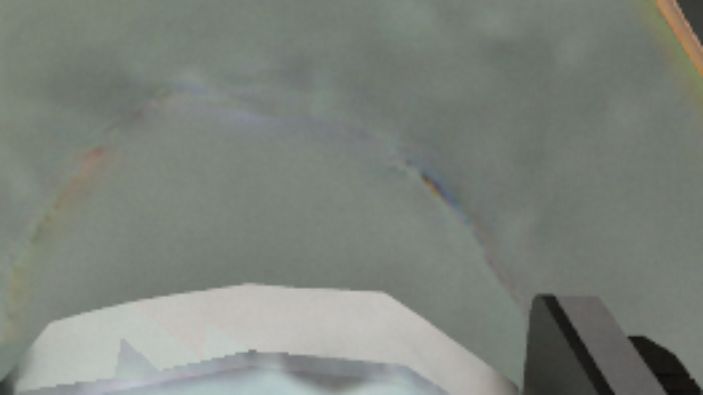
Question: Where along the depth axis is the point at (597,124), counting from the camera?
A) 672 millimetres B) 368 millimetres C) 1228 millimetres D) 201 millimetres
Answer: D)

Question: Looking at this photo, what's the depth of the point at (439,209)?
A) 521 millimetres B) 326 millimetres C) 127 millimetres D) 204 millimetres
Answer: D)

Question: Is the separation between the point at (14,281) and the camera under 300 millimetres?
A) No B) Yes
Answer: B)

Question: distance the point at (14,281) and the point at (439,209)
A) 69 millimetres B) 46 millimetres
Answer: A)

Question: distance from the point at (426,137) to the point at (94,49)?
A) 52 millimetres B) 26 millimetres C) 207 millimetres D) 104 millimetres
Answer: A)

